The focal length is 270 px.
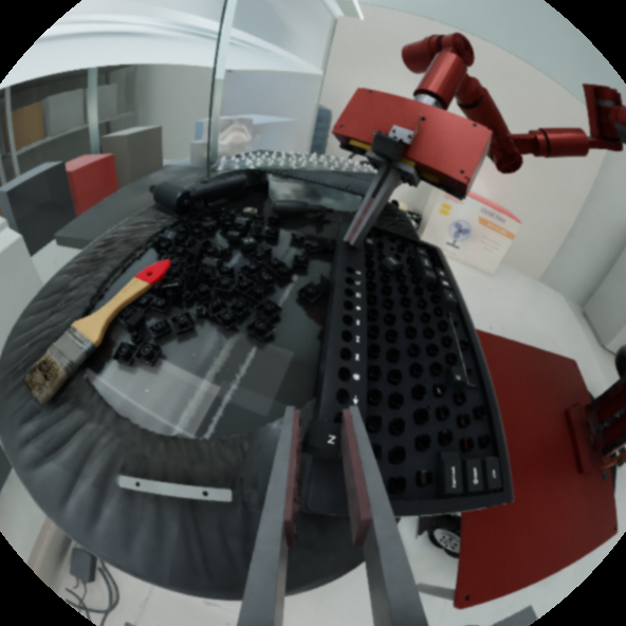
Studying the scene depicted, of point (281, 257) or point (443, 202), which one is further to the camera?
point (443, 202)

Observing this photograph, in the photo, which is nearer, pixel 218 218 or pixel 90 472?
pixel 90 472

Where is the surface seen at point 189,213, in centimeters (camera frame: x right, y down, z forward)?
(-17.1, -13.8, 32.2)

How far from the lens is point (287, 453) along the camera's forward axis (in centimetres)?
7.9

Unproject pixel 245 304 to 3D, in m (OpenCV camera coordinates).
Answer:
(-0.057, -0.008, 0.221)

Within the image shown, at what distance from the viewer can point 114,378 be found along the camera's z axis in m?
0.151

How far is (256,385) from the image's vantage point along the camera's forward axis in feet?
0.572

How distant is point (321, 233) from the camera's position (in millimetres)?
340

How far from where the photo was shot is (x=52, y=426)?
0.108 meters

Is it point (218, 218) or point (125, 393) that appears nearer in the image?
point (125, 393)

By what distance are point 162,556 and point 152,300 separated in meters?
0.192

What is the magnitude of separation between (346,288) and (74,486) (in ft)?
0.845

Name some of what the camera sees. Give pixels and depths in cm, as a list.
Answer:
- paint brush (40, 383): 11.1 cm

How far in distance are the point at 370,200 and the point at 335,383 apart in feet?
0.622

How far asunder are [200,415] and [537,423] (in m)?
0.606

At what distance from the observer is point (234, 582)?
8.2 centimetres

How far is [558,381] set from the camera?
468 mm

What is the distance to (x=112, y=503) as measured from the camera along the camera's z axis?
92 millimetres
